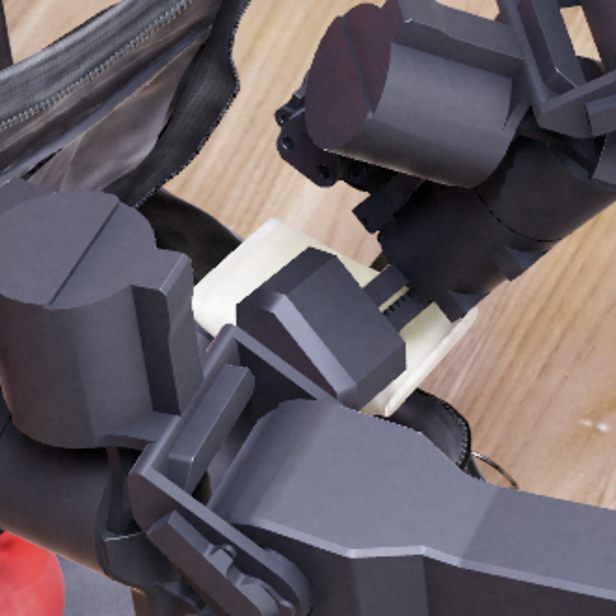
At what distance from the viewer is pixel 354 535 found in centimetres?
124.1

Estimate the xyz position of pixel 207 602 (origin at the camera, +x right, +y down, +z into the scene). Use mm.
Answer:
(-32, 94, 1266)

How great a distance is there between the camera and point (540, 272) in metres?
1.93

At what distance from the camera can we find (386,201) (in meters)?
1.54

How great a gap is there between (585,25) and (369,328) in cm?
56.8

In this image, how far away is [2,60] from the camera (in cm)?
195.1

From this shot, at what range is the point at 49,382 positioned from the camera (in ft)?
4.08

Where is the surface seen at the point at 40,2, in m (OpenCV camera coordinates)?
(-0.138, -0.157, 2.030)

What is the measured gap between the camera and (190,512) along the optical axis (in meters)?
1.24

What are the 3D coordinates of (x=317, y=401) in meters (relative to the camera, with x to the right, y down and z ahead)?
(0.003, 0.030, 1.285)

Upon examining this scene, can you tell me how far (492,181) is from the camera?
150.3cm

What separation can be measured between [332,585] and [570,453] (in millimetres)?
603

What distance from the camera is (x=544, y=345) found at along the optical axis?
1.89 meters

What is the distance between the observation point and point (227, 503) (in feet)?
4.12
